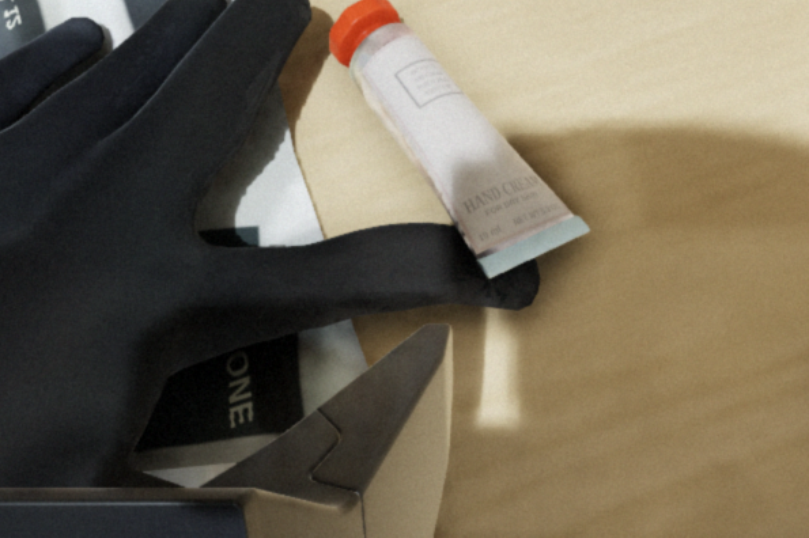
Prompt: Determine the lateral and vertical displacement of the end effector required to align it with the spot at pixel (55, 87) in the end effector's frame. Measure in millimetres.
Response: The gripper should go 135mm left and 26mm up.

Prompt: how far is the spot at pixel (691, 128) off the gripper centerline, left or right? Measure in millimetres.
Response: Best guess: 28mm right.

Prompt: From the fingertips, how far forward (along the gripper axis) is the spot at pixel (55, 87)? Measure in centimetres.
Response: Still 9.0cm.

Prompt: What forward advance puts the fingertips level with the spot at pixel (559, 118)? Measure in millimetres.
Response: About 89mm.

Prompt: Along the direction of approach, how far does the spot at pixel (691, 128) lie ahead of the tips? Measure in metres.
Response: About 0.087m along the axis.

